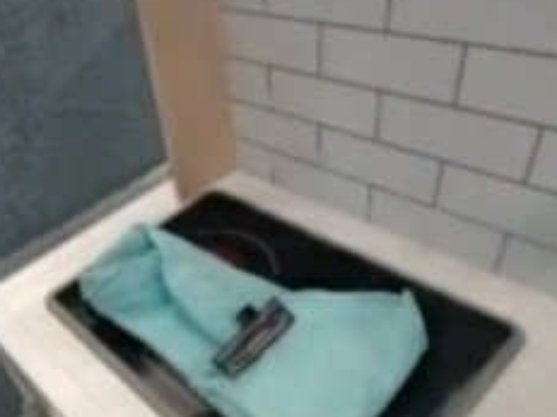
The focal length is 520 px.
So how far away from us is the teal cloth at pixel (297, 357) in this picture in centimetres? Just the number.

29.6

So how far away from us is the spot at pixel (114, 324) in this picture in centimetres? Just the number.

35.0

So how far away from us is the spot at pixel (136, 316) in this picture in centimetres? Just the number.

35.1

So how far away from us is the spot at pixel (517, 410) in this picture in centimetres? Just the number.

30.1

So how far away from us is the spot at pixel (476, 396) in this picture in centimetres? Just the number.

30.4

